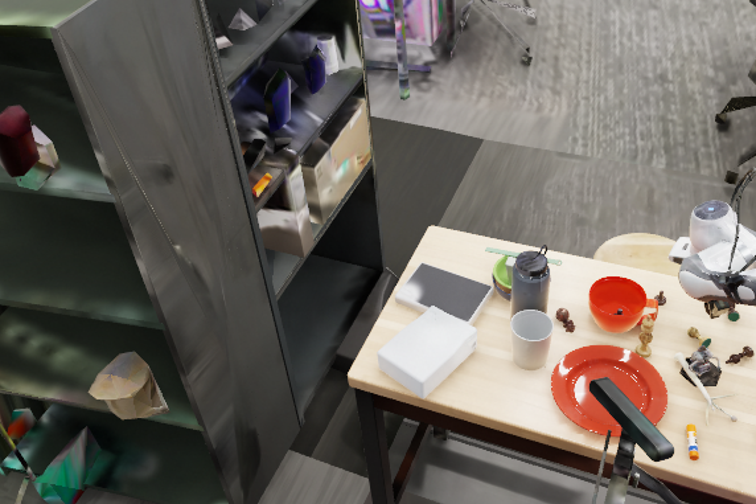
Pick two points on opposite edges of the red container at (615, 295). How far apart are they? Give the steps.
Actual span ≈ 16.3 cm
Opposite edges: (588, 304), (657, 304)
Span in the image = 657 - 588 = 69 px
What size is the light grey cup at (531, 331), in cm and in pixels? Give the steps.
Actual span ≈ 14.3 cm
Opposite edges: (531, 309), (531, 370)
Span in the image = 370 - 309 = 61 px
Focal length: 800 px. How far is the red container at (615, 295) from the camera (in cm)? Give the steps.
Distance = focal length × actual span / span in the image = 800 × 16.3 / 69 = 189.0 cm
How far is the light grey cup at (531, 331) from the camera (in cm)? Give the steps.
Distance = focal length × actual span / span in the image = 800 × 14.3 / 61 = 187.5 cm
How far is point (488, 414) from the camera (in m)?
1.837
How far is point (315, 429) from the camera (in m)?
3.032
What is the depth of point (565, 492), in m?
2.748
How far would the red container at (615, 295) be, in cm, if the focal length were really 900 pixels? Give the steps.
Distance = focal length × actual span / span in the image = 900 × 16.3 / 69 = 212.6 cm
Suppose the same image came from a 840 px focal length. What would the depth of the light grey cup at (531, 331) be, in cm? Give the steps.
Distance = focal length × actual span / span in the image = 840 × 14.3 / 61 = 196.9 cm
